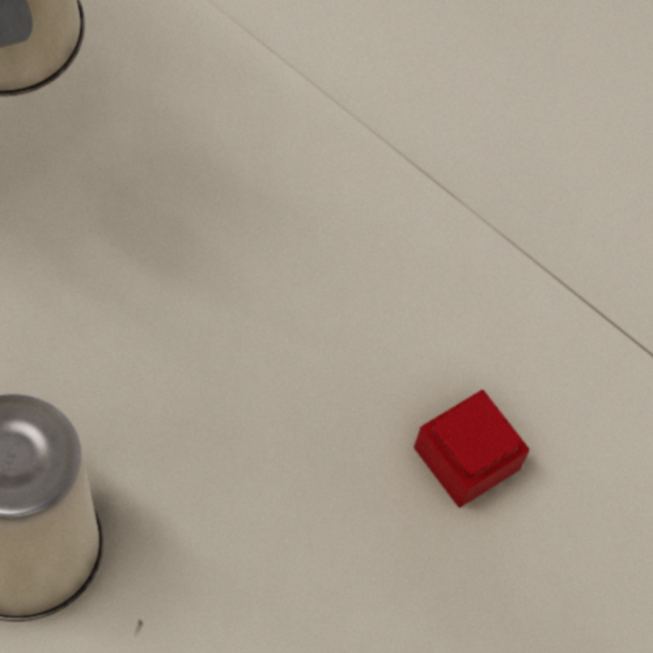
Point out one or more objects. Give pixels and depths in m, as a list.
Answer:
- silver cup (41, 508): 0.631 m
- small red block (467, 465): 0.718 m

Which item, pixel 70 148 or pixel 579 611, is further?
pixel 70 148

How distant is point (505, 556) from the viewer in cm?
72.7

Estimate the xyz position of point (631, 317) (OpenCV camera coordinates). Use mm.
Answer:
(129, -4, 785)

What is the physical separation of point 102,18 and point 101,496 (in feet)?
0.747

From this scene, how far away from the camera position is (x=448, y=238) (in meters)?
0.794

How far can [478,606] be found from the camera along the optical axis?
71.7 cm

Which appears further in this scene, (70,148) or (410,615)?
(70,148)

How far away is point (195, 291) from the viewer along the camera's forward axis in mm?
770

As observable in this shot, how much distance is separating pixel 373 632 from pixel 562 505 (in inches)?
3.69

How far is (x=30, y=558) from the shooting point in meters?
0.656

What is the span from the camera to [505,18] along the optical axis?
0.854 m

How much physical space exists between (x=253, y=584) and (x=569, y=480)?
135 mm

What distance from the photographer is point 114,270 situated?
0.770 m

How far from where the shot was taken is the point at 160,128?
80.5cm

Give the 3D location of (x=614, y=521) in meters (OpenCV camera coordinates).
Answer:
(0.115, 0.078, 0.739)

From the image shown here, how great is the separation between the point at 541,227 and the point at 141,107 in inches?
7.07
